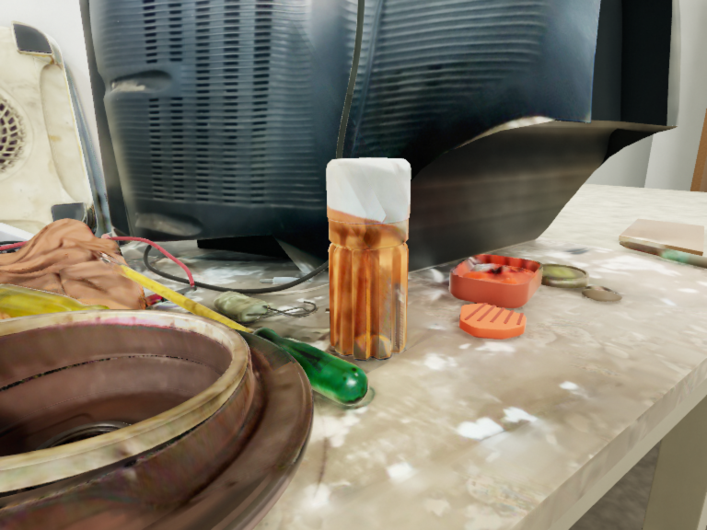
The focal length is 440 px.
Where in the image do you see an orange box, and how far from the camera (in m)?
(463, 284), 0.399 m

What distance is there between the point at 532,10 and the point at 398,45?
0.354 feet

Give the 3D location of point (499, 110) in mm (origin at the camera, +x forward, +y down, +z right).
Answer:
(310, -109, 103)

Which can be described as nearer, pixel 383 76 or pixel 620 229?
pixel 383 76

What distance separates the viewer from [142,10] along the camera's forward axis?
1.431ft

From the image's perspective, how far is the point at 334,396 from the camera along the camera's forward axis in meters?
0.239

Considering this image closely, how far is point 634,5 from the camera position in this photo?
414 mm

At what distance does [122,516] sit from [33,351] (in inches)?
5.50

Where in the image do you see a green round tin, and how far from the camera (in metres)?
(555,274), 0.453 metres

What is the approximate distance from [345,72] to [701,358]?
0.357m

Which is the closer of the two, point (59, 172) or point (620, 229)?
point (59, 172)

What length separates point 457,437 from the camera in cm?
22.0

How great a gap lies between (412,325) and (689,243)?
1.525 feet

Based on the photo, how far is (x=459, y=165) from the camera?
38.3 centimetres

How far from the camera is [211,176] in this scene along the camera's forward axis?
1.447ft

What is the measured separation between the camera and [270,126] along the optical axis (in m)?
0.418

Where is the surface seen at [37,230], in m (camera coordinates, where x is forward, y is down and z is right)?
(0.532, -0.042, -0.382)

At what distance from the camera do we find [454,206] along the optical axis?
43.5 centimetres

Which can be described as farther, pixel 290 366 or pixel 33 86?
pixel 33 86

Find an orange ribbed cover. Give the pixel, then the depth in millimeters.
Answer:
(497, 318), 340 millimeters
